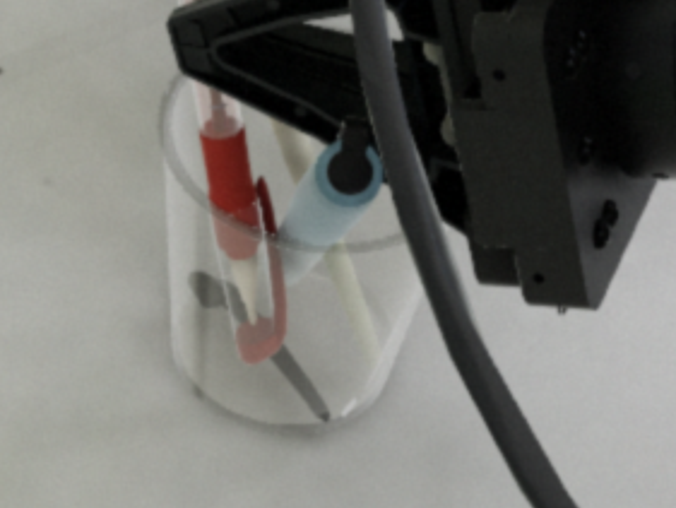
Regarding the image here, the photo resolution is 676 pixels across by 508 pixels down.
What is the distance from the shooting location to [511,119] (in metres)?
0.41

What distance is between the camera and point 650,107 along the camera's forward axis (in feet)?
1.39

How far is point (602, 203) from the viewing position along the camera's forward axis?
0.43 m

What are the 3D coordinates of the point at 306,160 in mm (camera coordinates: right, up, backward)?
(-7, 22, -533)

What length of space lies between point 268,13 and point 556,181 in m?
0.09

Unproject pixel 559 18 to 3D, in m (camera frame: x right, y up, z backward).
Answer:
(0.039, 0.042, -0.403)

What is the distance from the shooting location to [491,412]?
1.022 feet

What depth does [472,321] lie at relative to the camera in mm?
318

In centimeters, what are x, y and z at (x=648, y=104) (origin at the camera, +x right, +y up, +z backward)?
(5.8, 2.8, -42.2)

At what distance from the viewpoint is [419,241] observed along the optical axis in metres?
0.32

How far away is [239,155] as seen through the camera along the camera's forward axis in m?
0.50

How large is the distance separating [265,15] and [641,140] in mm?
88

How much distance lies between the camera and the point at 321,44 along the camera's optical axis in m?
0.49

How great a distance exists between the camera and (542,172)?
0.41 meters
